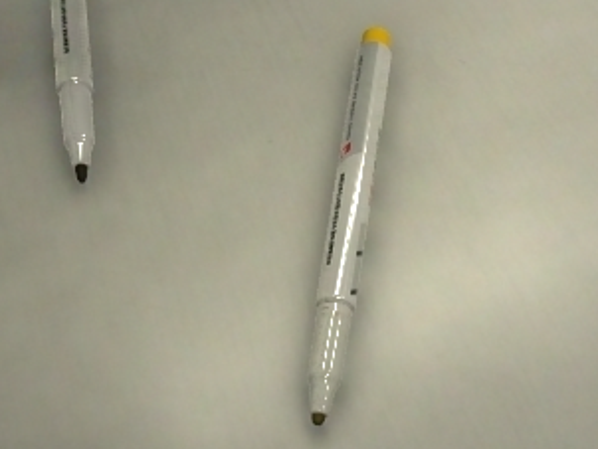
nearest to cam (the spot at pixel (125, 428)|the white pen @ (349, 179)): the spot at pixel (125, 428)
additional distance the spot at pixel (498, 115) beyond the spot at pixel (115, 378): 4.9 centimeters
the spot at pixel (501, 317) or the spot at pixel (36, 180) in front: the spot at pixel (501, 317)
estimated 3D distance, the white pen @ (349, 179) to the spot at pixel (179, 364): 6.7 centimeters
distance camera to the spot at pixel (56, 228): 22.4 centimeters
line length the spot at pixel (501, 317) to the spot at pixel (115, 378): 9.8 centimeters
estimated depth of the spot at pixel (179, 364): 19.8 centimeters
